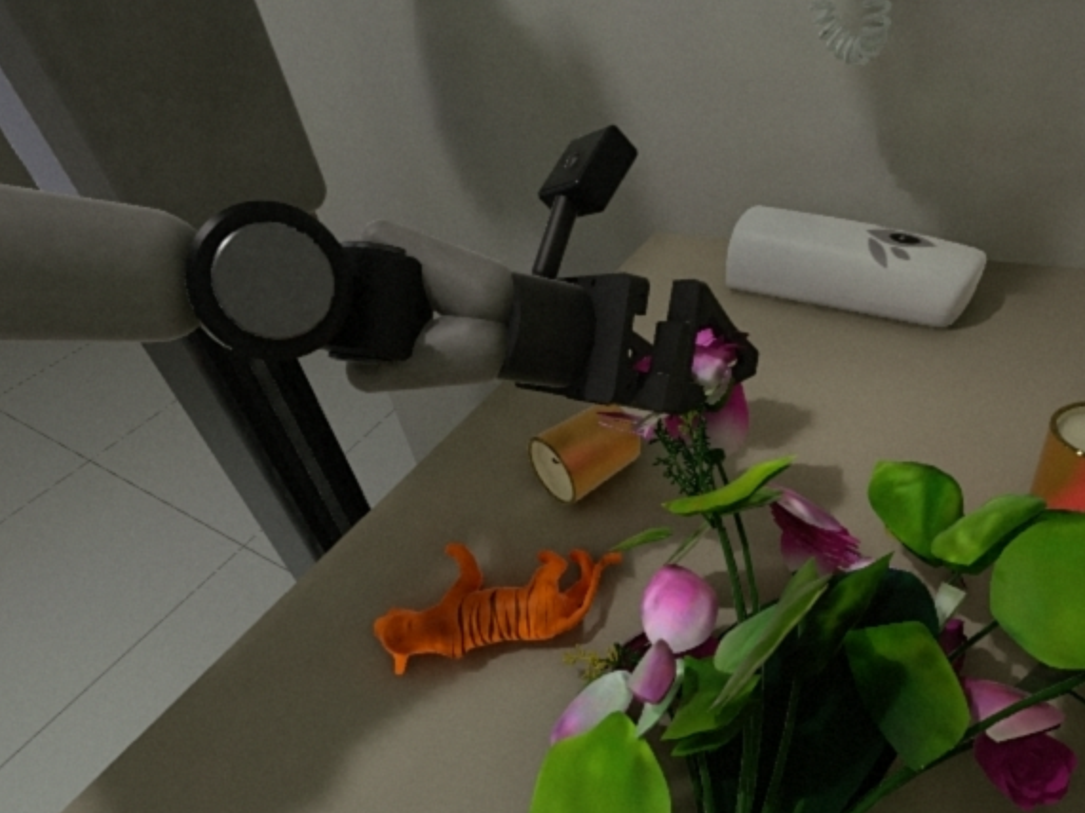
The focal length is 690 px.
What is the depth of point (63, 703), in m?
1.423
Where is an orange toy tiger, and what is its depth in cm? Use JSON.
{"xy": [409, 633], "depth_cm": 38.4}
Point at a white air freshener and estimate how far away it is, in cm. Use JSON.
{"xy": [818, 257], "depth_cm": 58.3}
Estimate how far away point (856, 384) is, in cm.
52.0
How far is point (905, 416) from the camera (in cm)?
48.4
